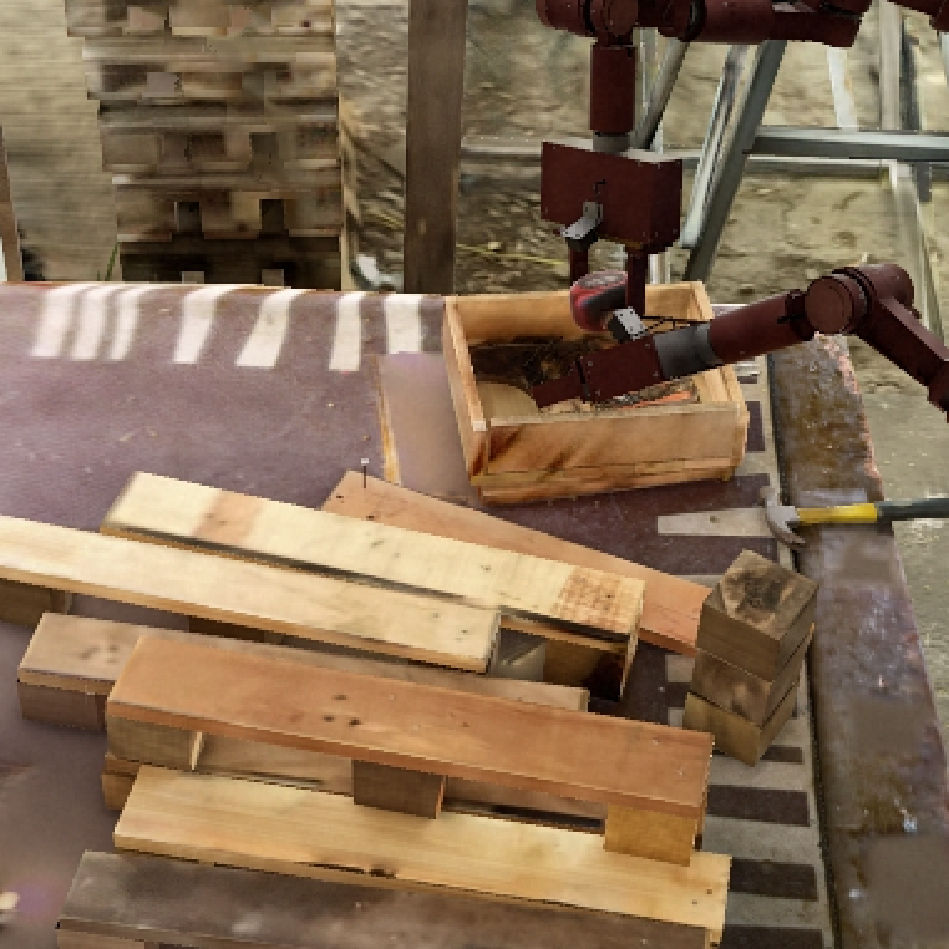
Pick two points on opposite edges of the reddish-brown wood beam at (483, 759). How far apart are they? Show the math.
Real span ≈ 54.0 cm
Opposite edges: (112, 690), (701, 800)
Span in the image = sqrt((701 - 112)^2 + (800 - 690)^2) = 599 px
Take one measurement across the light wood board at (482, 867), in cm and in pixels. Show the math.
Real span ≈ 55.2 cm
Opposite edges: (132, 790), (724, 921)
Span in the image = sqrt((724 - 132)^2 + (921 - 790)^2) = 606 px
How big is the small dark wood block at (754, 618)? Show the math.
Real span ≈ 10.8 cm
Opposite edges: (731, 664), (781, 565)
Span in the image = sqrt((781 - 731)^2 + (664 - 565)^2) = 111 px
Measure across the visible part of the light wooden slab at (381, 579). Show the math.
Real span ≈ 57.2 cm
Opposite edges: (107, 511), (637, 643)
Span in the image = sqrt((637 - 107)^2 + (643 - 511)^2) = 546 px
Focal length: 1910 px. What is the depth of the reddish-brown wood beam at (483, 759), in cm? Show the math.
Depth = focal length * real span / span in the image = 1910 * 54.0 / 599 = 172.2 cm
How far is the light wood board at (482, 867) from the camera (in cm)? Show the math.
Depth = focal length * real span / span in the image = 1910 * 55.2 / 606 = 174.0 cm
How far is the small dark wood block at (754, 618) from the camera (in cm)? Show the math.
Depth = focal length * real span / span in the image = 1910 * 10.8 / 111 = 185.8 cm
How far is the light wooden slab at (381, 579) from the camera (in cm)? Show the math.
Depth = focal length * real span / span in the image = 1910 * 57.2 / 546 = 200.1 cm
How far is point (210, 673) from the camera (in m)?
1.758
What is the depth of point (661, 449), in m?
2.181
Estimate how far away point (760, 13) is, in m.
2.033
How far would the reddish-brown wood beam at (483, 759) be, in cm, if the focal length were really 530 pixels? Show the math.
Depth = focal length * real span / span in the image = 530 * 54.0 / 599 = 47.8 cm
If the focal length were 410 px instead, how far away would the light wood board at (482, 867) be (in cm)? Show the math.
Depth = focal length * real span / span in the image = 410 * 55.2 / 606 = 37.3 cm
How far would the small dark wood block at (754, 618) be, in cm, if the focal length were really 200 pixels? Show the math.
Depth = focal length * real span / span in the image = 200 * 10.8 / 111 = 19.5 cm
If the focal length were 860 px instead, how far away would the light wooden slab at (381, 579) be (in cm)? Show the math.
Depth = focal length * real span / span in the image = 860 * 57.2 / 546 = 90.1 cm
